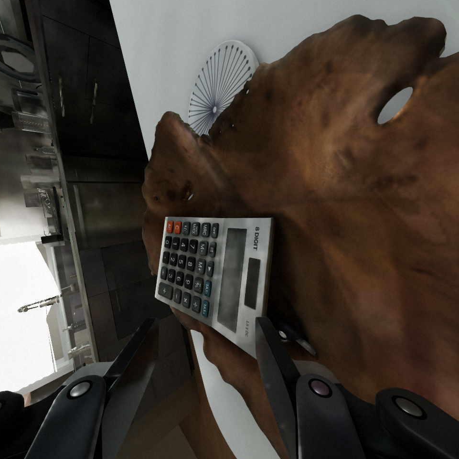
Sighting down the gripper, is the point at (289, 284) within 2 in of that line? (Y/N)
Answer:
N
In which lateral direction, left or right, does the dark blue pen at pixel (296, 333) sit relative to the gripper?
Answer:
My answer: right.
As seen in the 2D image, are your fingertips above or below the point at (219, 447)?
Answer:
In the 2D image, the fingertips are above the point at (219, 447).
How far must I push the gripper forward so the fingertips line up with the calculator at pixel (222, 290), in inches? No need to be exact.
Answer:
Something like 2 in.
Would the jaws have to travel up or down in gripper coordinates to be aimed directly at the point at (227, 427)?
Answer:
It's down.
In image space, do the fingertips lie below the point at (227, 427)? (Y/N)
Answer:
N.
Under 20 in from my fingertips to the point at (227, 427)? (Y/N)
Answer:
Y
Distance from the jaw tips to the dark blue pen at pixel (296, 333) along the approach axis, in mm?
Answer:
The dark blue pen at pixel (296, 333): 26 mm.
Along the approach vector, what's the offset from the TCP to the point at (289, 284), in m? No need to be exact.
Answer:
0.04 m along the approach axis.
